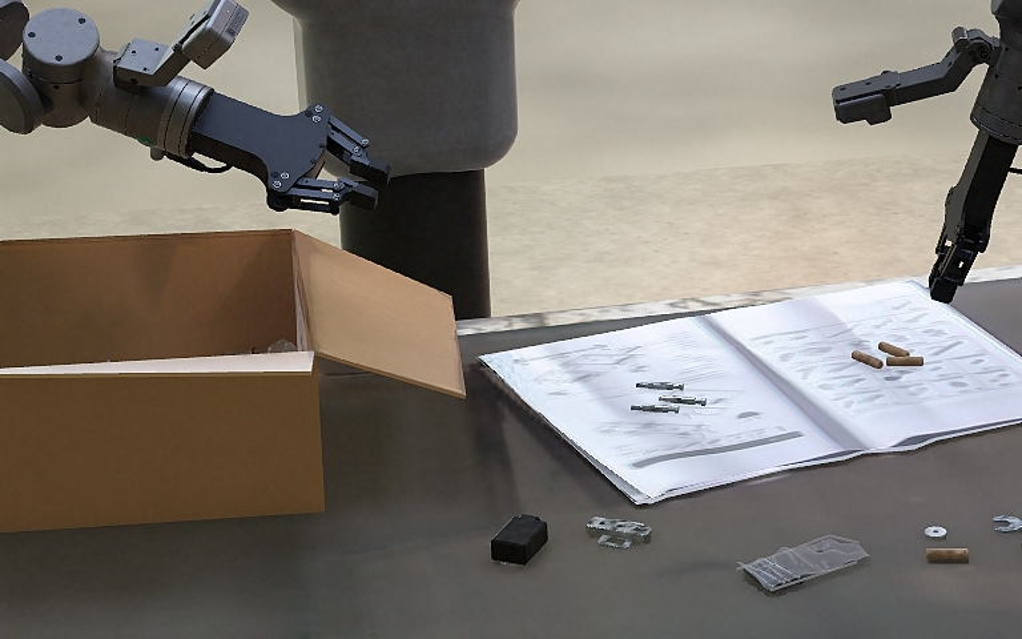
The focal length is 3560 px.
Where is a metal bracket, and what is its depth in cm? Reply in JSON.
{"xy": [634, 529], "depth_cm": 261.9}
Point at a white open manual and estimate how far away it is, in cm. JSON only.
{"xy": [783, 401], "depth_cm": 281.4}
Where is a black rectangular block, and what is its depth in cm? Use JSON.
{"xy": [530, 541], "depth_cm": 258.6}
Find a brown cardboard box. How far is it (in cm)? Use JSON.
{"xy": [155, 312], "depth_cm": 285.5}
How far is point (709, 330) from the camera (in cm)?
294.7
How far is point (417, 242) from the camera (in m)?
3.071
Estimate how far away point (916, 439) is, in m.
2.740
